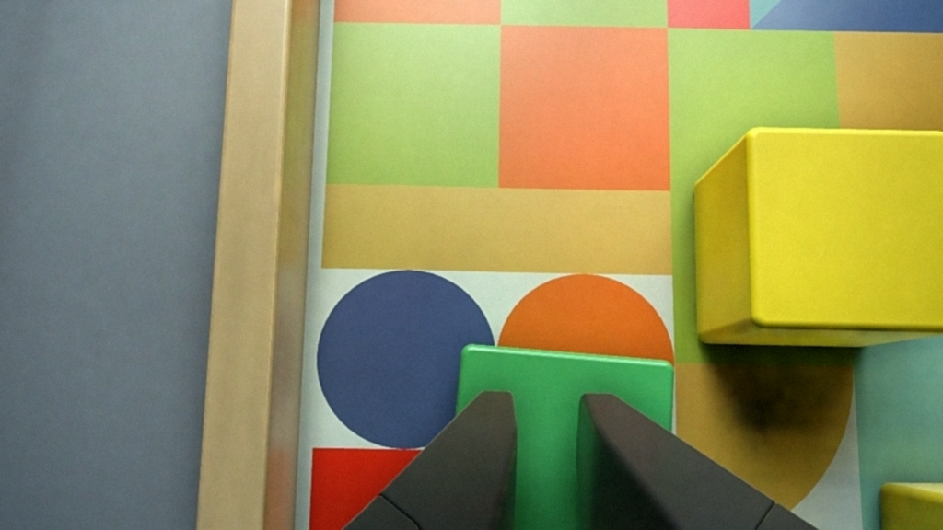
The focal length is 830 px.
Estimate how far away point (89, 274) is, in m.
0.15
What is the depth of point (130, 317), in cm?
14.9
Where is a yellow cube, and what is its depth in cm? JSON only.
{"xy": [868, 222], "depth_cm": 11.5}
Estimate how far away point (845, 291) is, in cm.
11.3
